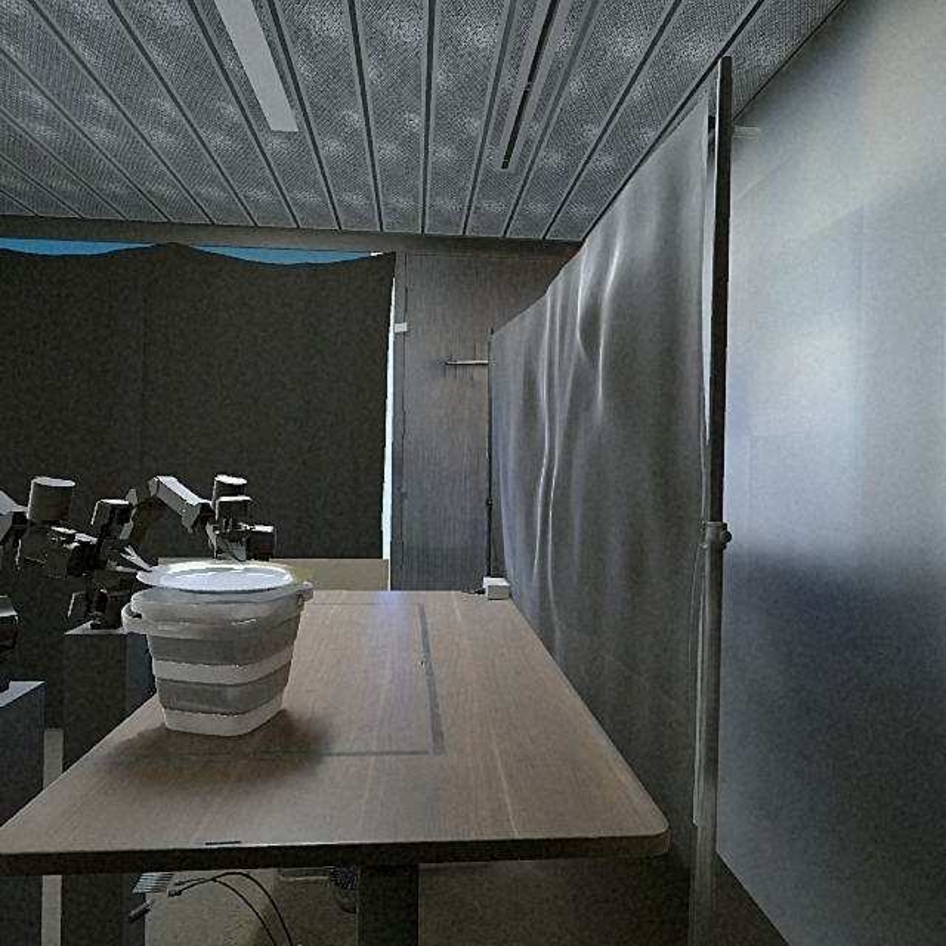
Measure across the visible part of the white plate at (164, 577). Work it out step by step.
Physical size ≈ 25.2 cm
Opposite edges: (137, 577), (311, 577)
Apparent size = 311 - 137 = 174 px
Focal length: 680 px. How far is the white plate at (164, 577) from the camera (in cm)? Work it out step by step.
Depth = focal length * physical size / apparent size = 680 * 25.2 / 174 = 98.5 cm
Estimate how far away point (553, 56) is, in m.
1.895
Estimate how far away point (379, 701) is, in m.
1.158
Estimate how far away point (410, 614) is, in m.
1.849
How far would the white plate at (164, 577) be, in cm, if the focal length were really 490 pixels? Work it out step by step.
Depth = focal length * physical size / apparent size = 490 * 25.2 / 174 = 71.0 cm
